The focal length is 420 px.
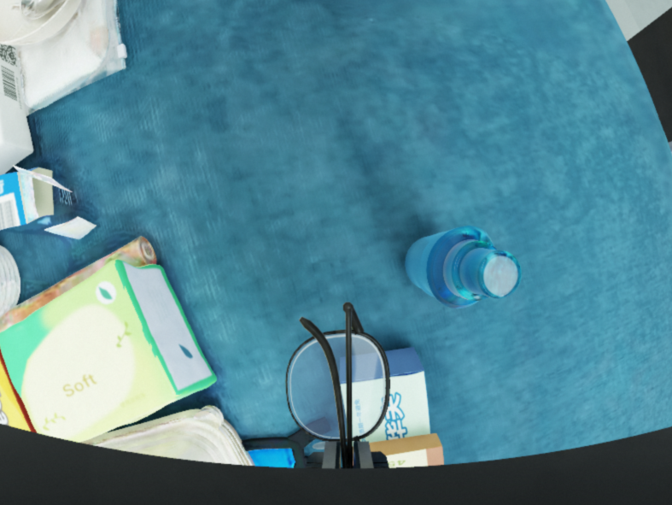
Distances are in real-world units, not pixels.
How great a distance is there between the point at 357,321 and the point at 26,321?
0.776 ft

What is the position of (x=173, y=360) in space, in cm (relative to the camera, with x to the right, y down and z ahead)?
(-10.5, 6.9, 25.5)

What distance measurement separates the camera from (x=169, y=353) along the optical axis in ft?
0.834

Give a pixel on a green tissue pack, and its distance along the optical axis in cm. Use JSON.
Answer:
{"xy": [112, 378], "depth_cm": 24.0}

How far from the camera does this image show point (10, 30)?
279 millimetres

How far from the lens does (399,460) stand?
0.234 meters

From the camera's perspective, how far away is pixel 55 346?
9.45 inches

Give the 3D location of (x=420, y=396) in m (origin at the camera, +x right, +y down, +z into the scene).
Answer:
(0.054, 0.091, 0.255)

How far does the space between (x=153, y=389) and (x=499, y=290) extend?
210 mm

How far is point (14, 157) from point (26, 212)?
0.071 meters

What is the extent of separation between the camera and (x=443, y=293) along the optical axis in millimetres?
200

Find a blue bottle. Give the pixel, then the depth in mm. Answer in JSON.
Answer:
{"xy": [477, 266], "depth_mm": 155}

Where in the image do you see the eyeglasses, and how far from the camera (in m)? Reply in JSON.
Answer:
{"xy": [343, 379], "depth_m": 0.178}

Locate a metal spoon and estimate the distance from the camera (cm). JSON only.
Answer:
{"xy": [34, 6], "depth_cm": 29.0}

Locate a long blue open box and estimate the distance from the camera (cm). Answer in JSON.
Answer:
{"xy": [29, 190], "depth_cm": 27.0}

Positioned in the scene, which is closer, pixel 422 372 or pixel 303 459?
pixel 422 372

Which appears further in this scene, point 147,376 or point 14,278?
point 14,278

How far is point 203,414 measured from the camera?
0.929ft

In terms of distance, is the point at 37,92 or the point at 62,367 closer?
the point at 62,367

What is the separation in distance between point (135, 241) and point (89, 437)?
14.7cm

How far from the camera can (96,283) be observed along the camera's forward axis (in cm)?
23.9

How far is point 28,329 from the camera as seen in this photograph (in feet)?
0.791
